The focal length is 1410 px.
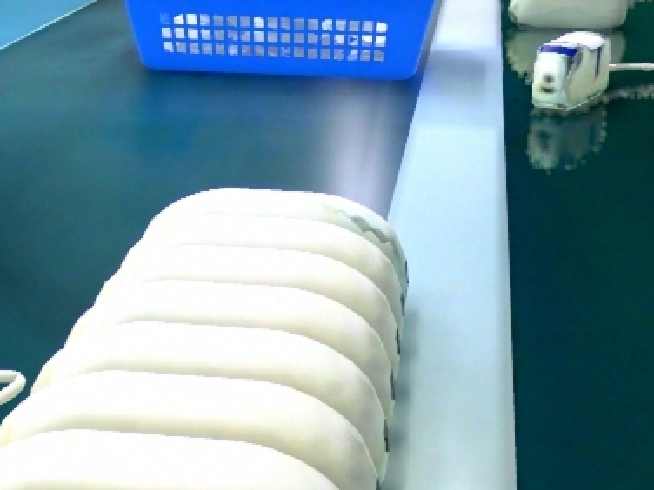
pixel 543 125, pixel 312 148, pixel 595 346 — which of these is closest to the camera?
pixel 595 346

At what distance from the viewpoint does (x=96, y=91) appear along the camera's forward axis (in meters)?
0.853

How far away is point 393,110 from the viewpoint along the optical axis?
0.822 metres

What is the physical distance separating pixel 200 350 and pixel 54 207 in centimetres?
28.0

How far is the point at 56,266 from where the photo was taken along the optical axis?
0.539m

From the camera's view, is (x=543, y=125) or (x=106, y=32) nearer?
(x=543, y=125)

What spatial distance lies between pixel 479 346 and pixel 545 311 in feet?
0.165

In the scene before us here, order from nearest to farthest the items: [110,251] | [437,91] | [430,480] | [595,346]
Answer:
1. [430,480]
2. [595,346]
3. [110,251]
4. [437,91]

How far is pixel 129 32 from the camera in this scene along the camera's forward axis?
3.492ft

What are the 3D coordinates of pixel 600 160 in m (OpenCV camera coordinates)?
(0.141, -0.044, 0.727)

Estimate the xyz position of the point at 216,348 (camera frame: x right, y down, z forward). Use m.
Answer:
(-0.028, 0.026, 0.353)

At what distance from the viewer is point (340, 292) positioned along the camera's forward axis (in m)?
0.411

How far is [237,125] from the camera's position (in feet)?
2.538

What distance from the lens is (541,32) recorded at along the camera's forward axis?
112.3 centimetres

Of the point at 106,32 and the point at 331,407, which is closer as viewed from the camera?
the point at 331,407

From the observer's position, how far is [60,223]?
23.34 inches

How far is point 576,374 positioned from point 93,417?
0.627ft

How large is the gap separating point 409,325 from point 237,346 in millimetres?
144

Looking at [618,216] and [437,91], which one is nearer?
[618,216]

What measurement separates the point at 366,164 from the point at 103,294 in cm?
29.5

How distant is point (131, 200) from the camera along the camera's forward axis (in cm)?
62.8

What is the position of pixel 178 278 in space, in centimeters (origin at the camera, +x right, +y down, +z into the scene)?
(-4.4, 1.0, 41.4)

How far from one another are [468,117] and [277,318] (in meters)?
0.446
